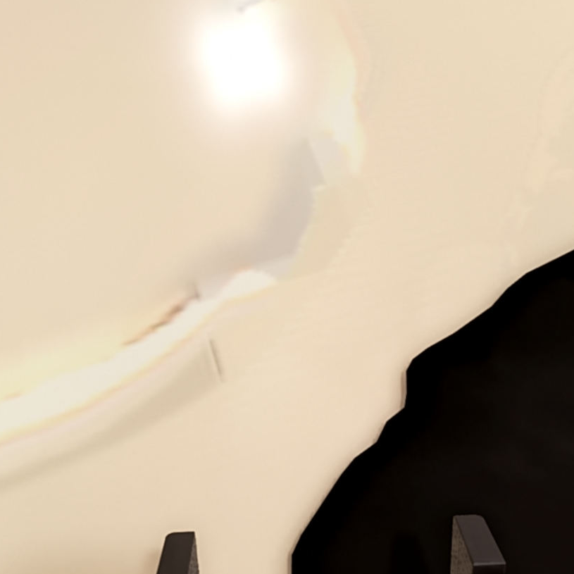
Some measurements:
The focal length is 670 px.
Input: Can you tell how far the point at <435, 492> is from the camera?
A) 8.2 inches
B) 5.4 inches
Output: A
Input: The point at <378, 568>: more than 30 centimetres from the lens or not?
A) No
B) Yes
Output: A
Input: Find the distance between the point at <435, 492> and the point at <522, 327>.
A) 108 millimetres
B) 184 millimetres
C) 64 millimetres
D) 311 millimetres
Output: C
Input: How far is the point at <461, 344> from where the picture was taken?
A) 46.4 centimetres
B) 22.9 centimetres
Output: B
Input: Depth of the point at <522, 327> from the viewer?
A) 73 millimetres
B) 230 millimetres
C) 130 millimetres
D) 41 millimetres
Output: B
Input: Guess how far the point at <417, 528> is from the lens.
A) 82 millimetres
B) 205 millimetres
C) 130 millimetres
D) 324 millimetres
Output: B
